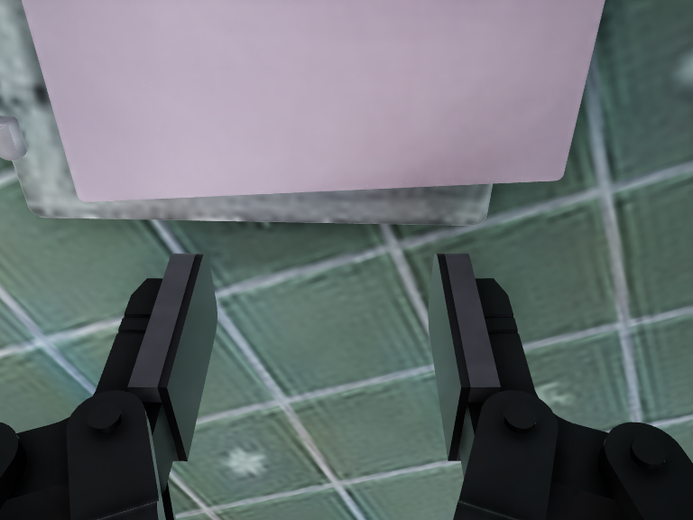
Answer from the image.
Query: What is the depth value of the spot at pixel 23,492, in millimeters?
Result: Roughly 101 millimeters.
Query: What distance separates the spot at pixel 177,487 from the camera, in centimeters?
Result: It's about 22.9 centimeters away.
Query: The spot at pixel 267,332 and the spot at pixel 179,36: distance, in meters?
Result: Best guess: 0.091 meters.
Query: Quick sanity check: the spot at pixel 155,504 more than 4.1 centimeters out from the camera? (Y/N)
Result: Y
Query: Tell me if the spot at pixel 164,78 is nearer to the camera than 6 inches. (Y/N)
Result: Y
